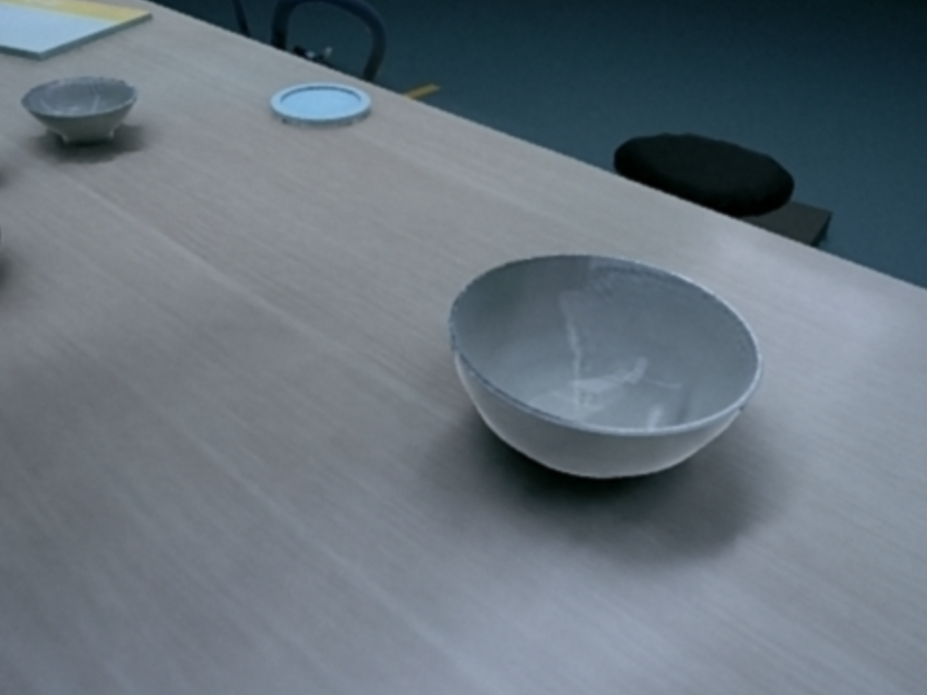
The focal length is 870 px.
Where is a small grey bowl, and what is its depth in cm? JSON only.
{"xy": [85, 96], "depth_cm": 62.2}
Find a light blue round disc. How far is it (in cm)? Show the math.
Pixel: (331, 96)
Opposite edges: (270, 104), (372, 104)
Size in the image = 372 - 270 = 102 px
Real size ≈ 7.7 cm
Depth = focal length * real size / size in the image = 870 * 7.7 / 102 = 65.7 cm
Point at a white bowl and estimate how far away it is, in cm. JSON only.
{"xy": [565, 400], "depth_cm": 38.9}
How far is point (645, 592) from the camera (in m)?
0.313
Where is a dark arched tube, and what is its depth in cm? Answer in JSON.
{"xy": [283, 27], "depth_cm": 232.3}
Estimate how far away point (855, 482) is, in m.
0.363
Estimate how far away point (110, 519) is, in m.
0.330
